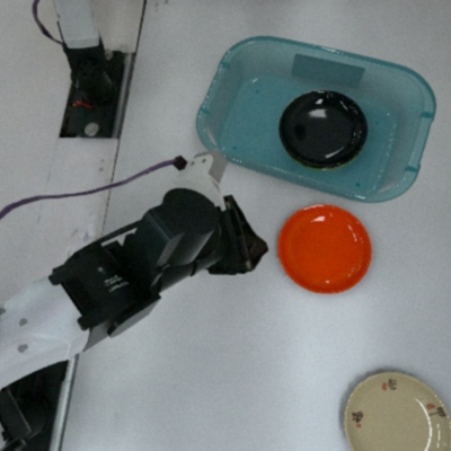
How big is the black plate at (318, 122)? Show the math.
Real size ≈ 15.0 cm
Edge pixels: (278, 129), (367, 129)
Size in pixels = 367 − 278 = 89 px
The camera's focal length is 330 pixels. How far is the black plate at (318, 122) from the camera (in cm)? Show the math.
Depth = focal length × real size / size in pixels = 330 × 15.0 / 89 = 55.6 cm
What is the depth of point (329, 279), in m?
0.549
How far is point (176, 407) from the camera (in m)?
0.535
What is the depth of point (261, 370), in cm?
53.3
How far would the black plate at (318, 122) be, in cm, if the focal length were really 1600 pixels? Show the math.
Depth = focal length × real size / size in pixels = 1600 × 15.0 / 89 = 269.7 cm
